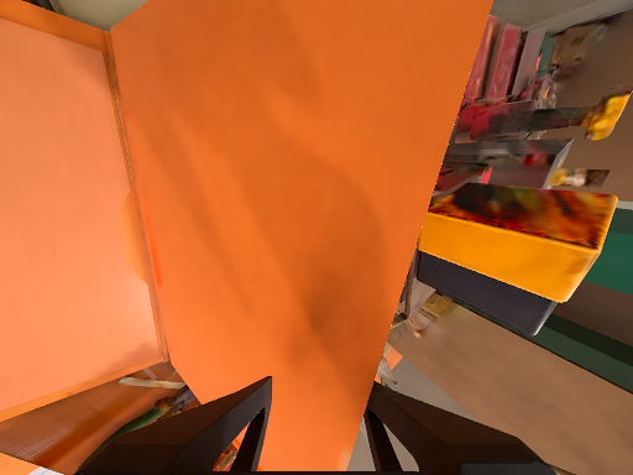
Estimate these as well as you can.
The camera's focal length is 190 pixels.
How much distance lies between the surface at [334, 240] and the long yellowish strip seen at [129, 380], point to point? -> 346 millimeters
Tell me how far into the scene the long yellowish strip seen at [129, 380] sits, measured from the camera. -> 242 millimeters
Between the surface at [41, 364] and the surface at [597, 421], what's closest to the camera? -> the surface at [41, 364]
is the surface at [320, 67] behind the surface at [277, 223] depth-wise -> no
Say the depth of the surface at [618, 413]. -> 266 millimeters
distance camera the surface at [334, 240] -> 78 millimeters
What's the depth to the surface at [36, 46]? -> 131 millimeters
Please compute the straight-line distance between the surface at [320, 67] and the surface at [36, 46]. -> 218 millimeters
